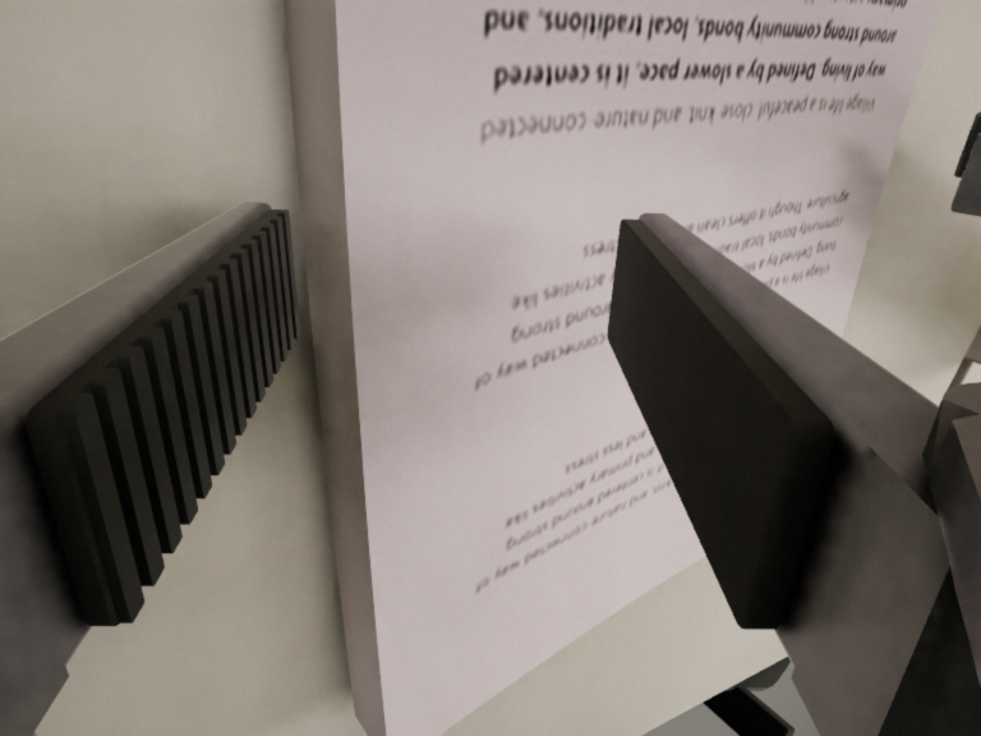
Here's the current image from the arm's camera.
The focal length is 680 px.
Prompt: find the forward offset of the spot at pixel x=687, y=532 from the fingertips along the gripper's axis
Use cm.
Response: Roughly 9.0 centimeters.

Prompt: find the forward offset of the spot at pixel x=279, y=136 from the fingertips along the gripper's axis
Use cm.
Response: Roughly 3.0 centimeters.

Prompt: find the forward offset of the spot at pixel x=532, y=68 from the fingertips along the gripper's axis
Use cm.
Response: Roughly 3.8 centimeters.

Prompt: gripper axis vs the spot at pixel x=279, y=136: inside 2 centimeters?
Response: nope

Prompt: What is the two-direction offset between the gripper axis and the spot at pixel x=687, y=532 in cm?
Response: 8.1 centimeters right and 13.0 centimeters down to line up with the spot at pixel x=687, y=532.

Prompt: lateral/vertical alignment correction for the spot at pixel x=532, y=68
Use cm.
Response: Go 1.5 centimeters right and 2.9 centimeters up.

